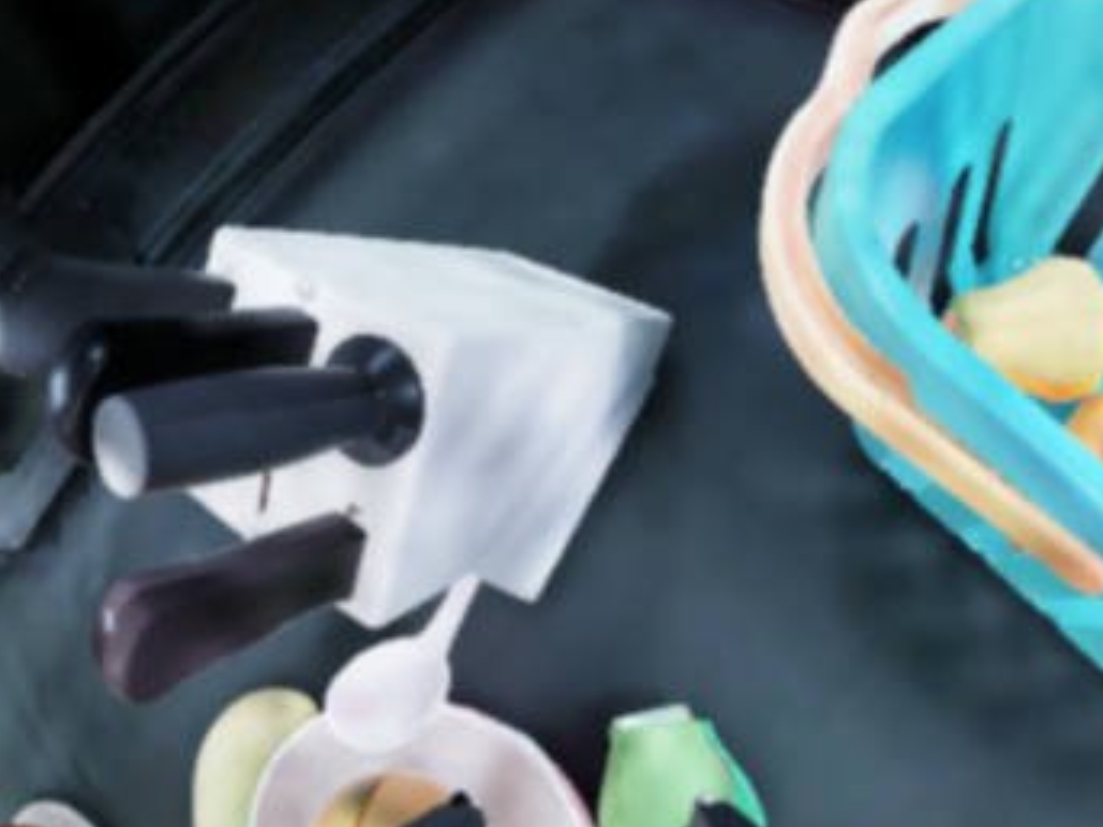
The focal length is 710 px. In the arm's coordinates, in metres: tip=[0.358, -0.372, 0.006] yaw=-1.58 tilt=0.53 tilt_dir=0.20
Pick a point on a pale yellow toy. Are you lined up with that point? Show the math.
Pale yellow toy: pixel (226, 806)
Going straight down, the gripper lands at: (610, 790)
Gap right in the picture ≈ -0.126 m
Gap up in the picture ≈ -0.022 m
Picture right, in the arm's axes = (cos(yaw), sin(yaw)) = (cos(-1.58), sin(-1.58)) = (-0.009, -1.000)
Picture up, in the arm's axes = (-sin(yaw), cos(yaw)) = (1.000, -0.009)
Move = gap right · picture right + gap up · picture up = -0.126 · (-0.009, -1.000) + (-0.022) · (1.000, -0.009) = (-0.021, 0.126) m
Target = tip + move = (0.358, -0.372) + (-0.021, 0.126) = (0.337, -0.246) m
Length of the move = √((-0.021)² + 0.126²) = 0.128 m
Lined up (within 0.02 m)? 0.128 ≥ 0.02, so no
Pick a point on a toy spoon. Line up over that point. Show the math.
Toy spoon: pixel (406, 677)
Going straight down, the gripper lands at: (610, 790)
Gap right in the picture ≈ -0.044 m
Gap up in the picture ≈ 0.031 m
Picture right, in the arm's axes = (cos(yaw), sin(yaw)) = (cos(-1.58), sin(-1.58)) = (-0.009, -1.000)
Picture up, in the arm's axes = (-sin(yaw), cos(yaw)) = (1.000, -0.009)
Move = gap right · picture right + gap up · picture up = -0.044 · (-0.009, -1.000) + 0.031 · (1.000, -0.009) = (0.031, 0.044) m
Target = tip + move = (0.358, -0.372) + (0.031, 0.044) = (0.389, -0.328) m
Length of the move = √(0.031² + 0.044²) = 0.054 m
Lined up to begin with (within 0.02 m)? 0.054 ≥ 0.02, so no
